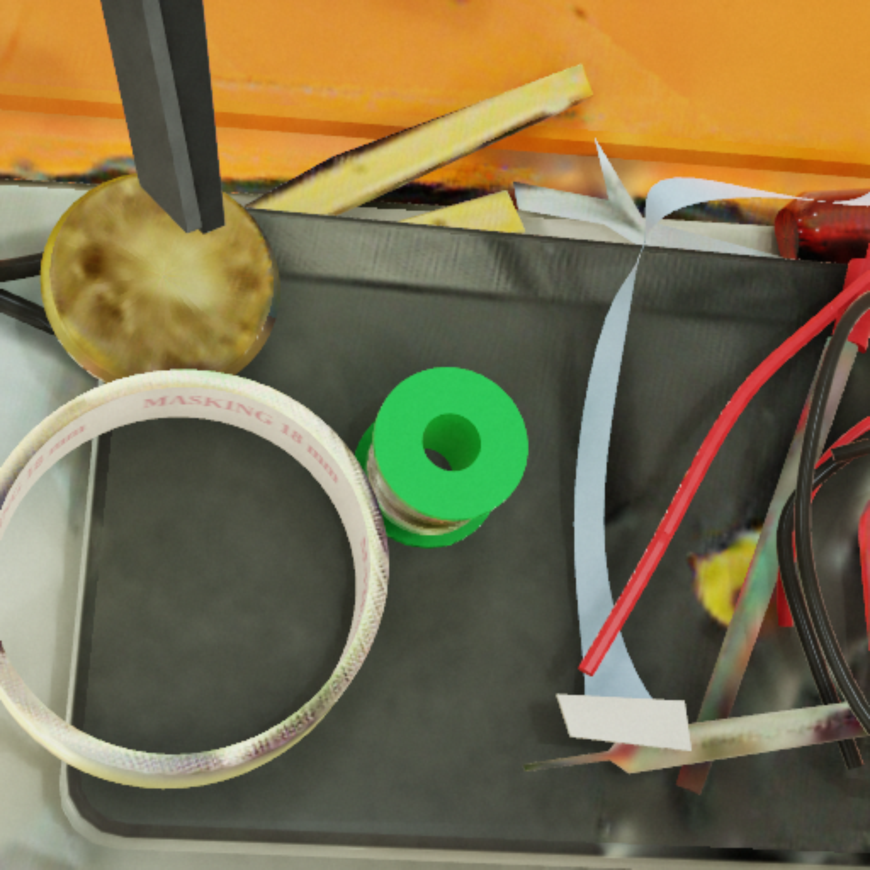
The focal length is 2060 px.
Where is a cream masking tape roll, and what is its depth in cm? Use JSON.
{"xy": [46, 449], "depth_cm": 44.1}
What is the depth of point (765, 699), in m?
0.475
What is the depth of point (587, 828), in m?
0.459
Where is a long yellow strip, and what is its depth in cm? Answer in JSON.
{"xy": [459, 133], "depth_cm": 53.6}
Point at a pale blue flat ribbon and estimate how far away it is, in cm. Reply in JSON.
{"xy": [597, 585], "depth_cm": 46.4}
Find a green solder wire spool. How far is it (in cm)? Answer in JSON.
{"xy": [418, 410], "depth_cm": 44.5}
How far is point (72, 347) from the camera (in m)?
0.461
